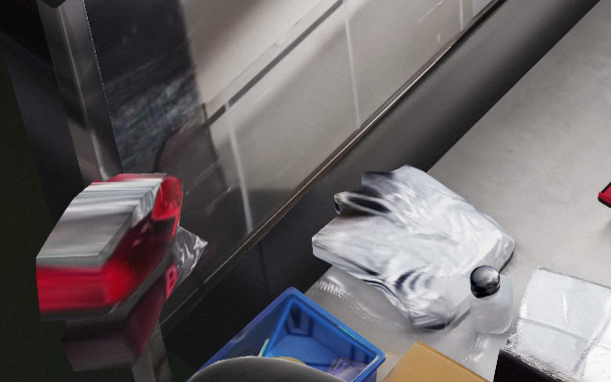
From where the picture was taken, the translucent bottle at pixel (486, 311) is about 3.0 m away.
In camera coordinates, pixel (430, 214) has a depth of 3.1 m.
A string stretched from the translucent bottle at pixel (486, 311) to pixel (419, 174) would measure 0.3 m.
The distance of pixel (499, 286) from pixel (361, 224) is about 0.2 m.
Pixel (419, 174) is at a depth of 3.2 m.
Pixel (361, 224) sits 3.1 m from the camera.
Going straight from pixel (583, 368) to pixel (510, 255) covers 0.2 m.
